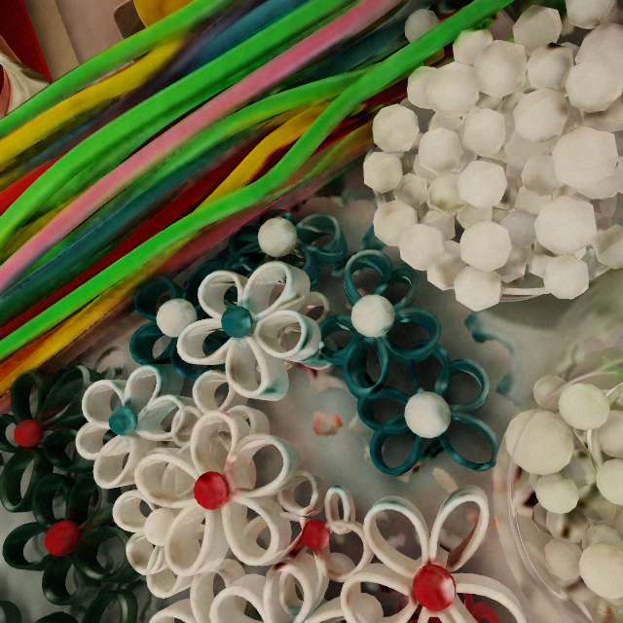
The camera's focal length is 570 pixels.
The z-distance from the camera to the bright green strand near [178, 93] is 19 centimeters.
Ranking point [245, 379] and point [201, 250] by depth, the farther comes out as point [201, 250].
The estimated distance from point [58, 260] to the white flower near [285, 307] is 9 centimeters.
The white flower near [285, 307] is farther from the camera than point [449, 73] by 3 centimeters.
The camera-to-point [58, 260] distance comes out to 21 centimeters.
